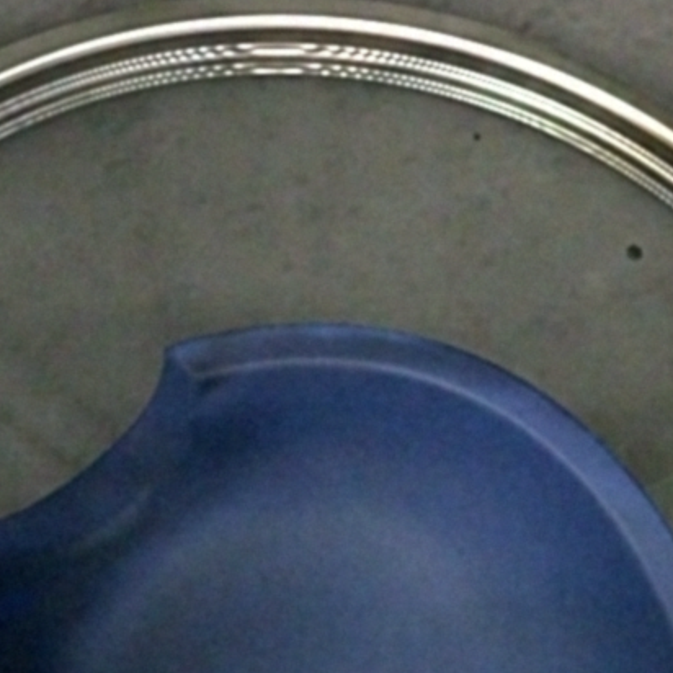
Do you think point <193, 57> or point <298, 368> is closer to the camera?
point <298, 368>
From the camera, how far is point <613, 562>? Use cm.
8.0 centimeters
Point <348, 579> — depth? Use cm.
8.5 centimeters
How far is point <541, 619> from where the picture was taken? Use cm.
8.4 centimeters
